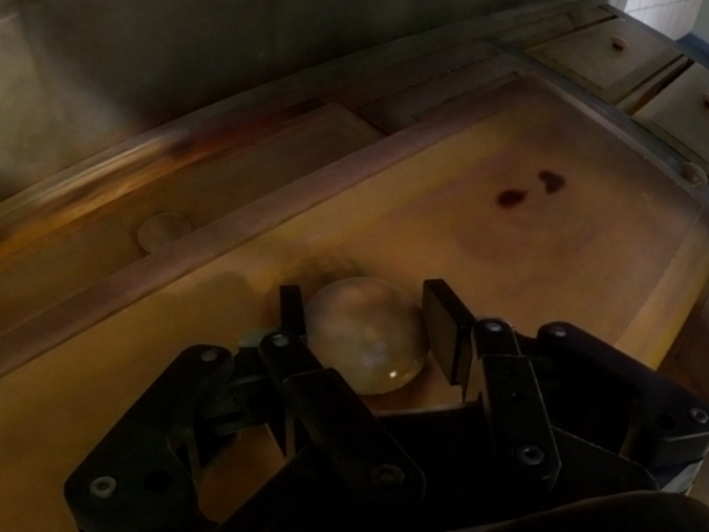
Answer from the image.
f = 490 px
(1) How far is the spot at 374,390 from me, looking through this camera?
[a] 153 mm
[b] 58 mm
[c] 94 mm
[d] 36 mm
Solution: a
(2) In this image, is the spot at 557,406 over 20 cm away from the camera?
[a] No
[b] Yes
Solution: a
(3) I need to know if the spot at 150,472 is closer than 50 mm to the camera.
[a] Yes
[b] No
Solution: b
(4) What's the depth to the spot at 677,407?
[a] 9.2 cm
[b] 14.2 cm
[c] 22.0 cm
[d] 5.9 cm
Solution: a
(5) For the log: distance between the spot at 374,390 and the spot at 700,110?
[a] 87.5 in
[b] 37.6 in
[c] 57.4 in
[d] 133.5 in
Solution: b
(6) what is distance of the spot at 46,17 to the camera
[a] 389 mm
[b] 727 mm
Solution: a
